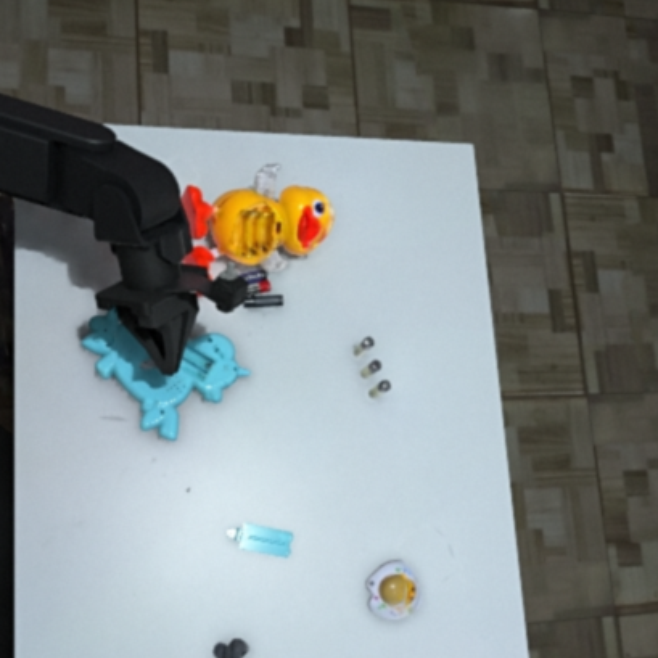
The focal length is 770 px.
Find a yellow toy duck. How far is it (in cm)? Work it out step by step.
Location: (240, 232)
Edge pixels: (255, 173), (260, 263)
Span in pixels = √((260 - 255)² + (263 - 173)²) = 90 px
Actual span ≈ 10.2 cm
Depth = focal length · actual span / span in pixels = 770 · 10.2 / 90 = 87.3 cm
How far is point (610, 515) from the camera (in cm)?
202.5
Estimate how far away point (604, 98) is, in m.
2.26
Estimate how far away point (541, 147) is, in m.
2.18
